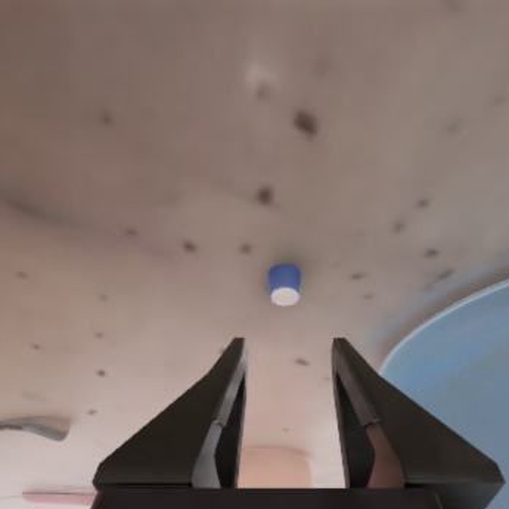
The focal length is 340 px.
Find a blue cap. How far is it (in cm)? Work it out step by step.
Position in the image: (284, 285)
Opposite edges: (284, 264), (284, 305)
Size in the image = 305 − 264 = 41 px
Real size ≈ 2.2 cm
Depth = focal length × real size ÷ size in the image = 340 × 2.2 ÷ 41 = 18.2 cm
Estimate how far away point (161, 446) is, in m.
0.08
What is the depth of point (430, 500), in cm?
6.6
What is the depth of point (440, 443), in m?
0.08
